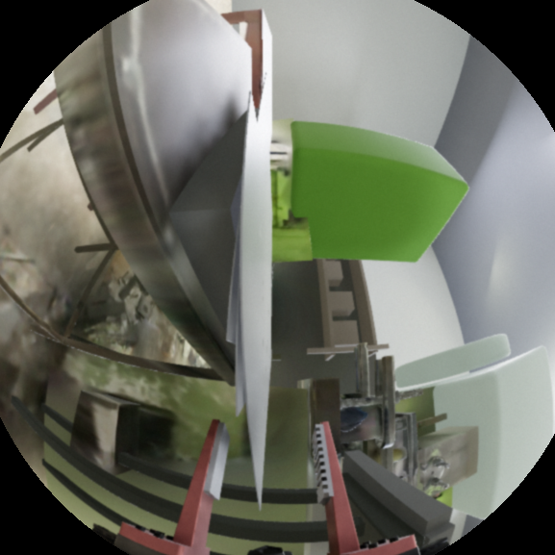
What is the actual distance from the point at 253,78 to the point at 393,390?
26.90 inches

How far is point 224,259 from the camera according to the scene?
10.4 centimetres

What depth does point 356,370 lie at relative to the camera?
0.541 m

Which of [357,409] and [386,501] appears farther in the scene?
[357,409]

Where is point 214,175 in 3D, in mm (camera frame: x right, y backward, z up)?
(-32, -98, 52)

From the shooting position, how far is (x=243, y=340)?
0.077 metres

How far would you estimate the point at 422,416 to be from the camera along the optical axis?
1.781 feet

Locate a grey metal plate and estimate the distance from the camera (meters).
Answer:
(241, 268), 0.075 meters

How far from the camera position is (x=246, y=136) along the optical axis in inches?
2.72

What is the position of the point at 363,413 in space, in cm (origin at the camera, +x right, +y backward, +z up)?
(17.9, -36.4, -28.4)

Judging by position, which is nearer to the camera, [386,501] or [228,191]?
[228,191]

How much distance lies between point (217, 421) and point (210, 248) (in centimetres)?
8.8

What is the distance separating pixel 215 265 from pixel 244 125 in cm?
14.7

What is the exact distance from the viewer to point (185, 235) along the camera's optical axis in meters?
0.090

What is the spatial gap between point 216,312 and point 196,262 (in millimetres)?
55

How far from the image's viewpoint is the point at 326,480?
0.060m

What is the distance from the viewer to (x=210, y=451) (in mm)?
73

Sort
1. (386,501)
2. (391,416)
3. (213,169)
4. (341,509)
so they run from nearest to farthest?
1. (341,509)
2. (213,169)
3. (386,501)
4. (391,416)
